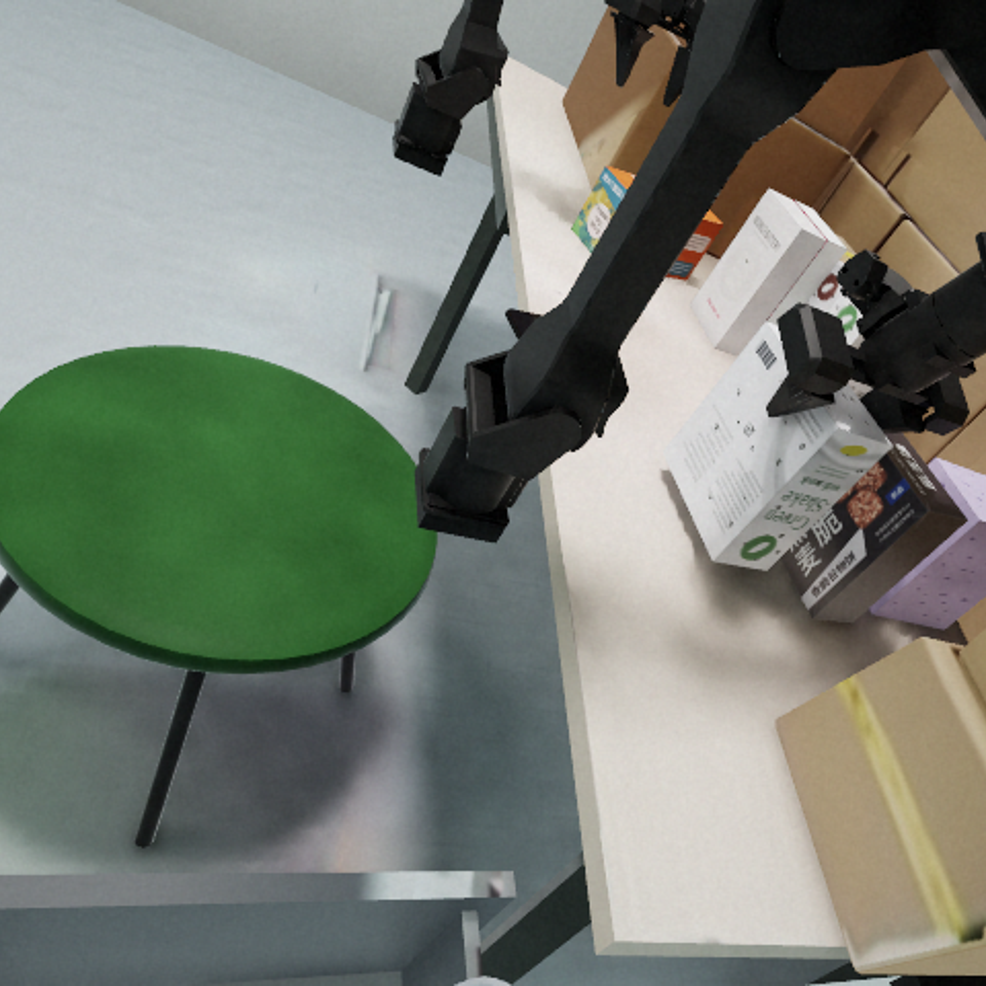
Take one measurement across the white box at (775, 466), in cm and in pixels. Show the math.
Physical size ≈ 15.1 cm
Edge pixels: (706, 396), (822, 515)
Size in the image = √((822 − 706)² + (515 − 396)²) = 166 px
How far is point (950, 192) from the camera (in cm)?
111.7
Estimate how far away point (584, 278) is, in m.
0.504
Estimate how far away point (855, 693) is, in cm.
56.1
